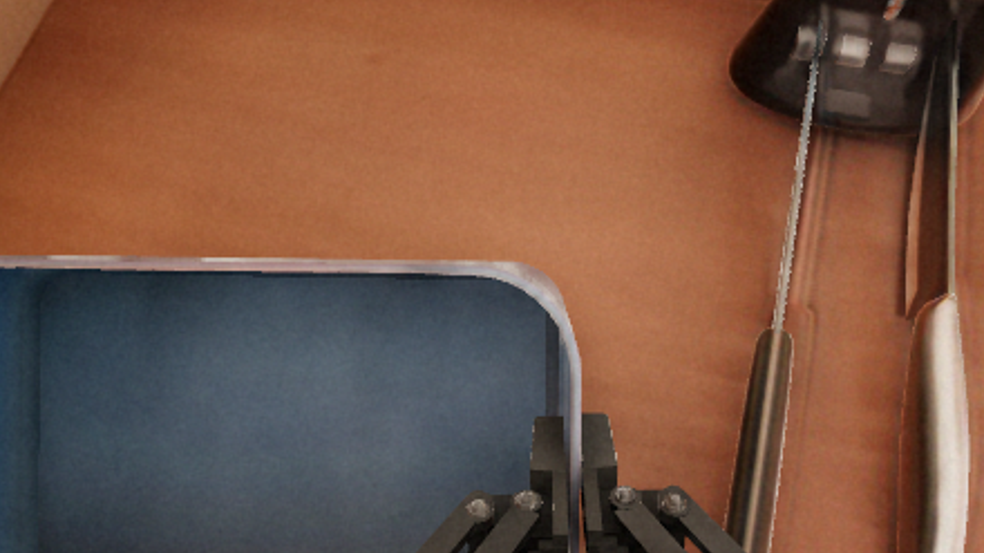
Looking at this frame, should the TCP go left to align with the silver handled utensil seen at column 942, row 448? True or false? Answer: False.
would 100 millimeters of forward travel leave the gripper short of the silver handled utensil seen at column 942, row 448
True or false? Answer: False.
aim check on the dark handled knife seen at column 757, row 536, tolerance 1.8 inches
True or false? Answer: False.
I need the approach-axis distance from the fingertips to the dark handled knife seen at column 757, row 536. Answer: 4.2 centimeters.
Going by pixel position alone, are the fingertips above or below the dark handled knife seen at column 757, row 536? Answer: Above.
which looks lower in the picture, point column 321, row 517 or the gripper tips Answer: Point column 321, row 517.
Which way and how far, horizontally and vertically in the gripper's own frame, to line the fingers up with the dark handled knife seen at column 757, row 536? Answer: Right by 7.0 centimeters / down by 8.2 centimeters.
